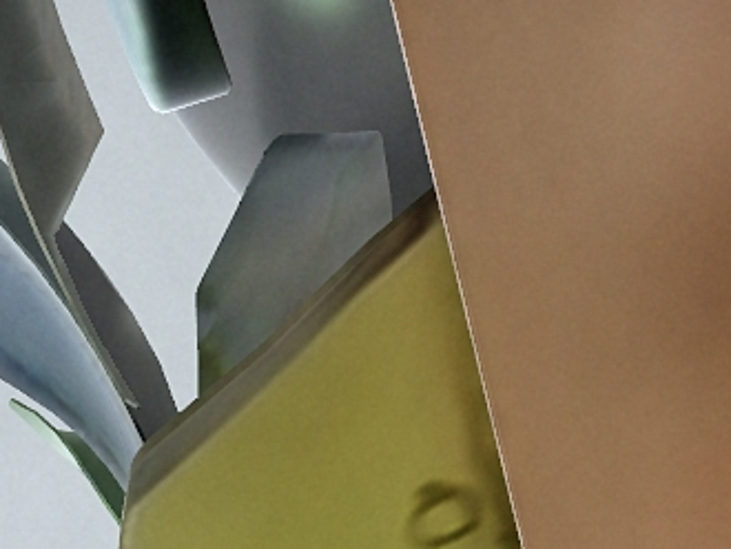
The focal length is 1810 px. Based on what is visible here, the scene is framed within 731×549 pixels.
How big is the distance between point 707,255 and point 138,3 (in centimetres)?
17.3

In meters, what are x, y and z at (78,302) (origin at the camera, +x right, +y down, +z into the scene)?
(-0.056, 0.005, 0.356)

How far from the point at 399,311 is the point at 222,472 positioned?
1.82 inches

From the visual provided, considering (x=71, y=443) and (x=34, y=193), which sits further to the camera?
(x=71, y=443)

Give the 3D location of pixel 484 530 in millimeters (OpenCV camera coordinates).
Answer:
(25, 54, 381)

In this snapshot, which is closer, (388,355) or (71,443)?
(388,355)

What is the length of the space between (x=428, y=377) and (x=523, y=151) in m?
0.05

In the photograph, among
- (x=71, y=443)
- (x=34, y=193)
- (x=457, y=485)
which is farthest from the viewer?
(x=71, y=443)

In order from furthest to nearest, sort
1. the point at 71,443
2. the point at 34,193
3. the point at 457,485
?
the point at 71,443, the point at 457,485, the point at 34,193

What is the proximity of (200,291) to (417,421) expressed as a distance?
0.168 ft

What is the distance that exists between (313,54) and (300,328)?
0.12m

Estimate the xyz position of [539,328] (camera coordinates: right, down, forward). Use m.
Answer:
(0.034, 0.011, 0.354)

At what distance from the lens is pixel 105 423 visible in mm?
383

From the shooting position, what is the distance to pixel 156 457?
341 millimetres

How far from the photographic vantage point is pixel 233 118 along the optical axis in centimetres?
46.5

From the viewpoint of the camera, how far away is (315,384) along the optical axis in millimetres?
350

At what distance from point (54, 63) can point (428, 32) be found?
77 mm

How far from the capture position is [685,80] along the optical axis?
338 millimetres

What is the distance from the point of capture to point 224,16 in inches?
17.83

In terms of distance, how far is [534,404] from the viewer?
1.183 ft

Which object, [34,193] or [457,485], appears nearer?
[34,193]

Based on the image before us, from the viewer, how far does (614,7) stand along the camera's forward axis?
0.33m

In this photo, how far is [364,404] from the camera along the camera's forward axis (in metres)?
0.36
